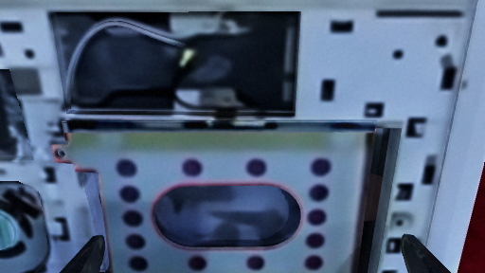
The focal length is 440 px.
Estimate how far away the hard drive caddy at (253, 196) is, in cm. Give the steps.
Physical size ≈ 10.1 cm
Endpoints: (100, 196), (380, 196)
Size in the image = 380 - 100 = 280 px
Depth = focal length * physical size / size in the image = 440 * 10.1 / 280 = 15.9 cm
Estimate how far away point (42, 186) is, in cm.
15.1
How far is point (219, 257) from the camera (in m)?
0.163
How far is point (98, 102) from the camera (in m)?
0.143
